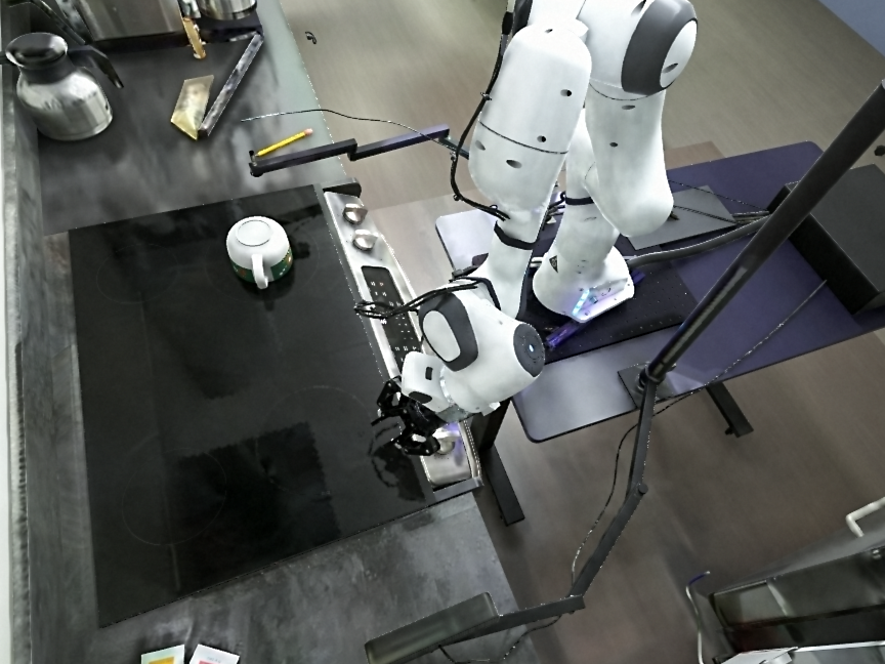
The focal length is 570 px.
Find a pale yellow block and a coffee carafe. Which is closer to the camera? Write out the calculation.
Pale yellow block: at (190, 115), depth: about 137.7 cm
Coffee carafe: at (62, 74), depth: about 122.8 cm
Depths: 122.8 < 137.7
Closer: coffee carafe
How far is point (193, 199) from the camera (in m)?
1.269
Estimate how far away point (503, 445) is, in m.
2.033
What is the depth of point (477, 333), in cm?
73.7
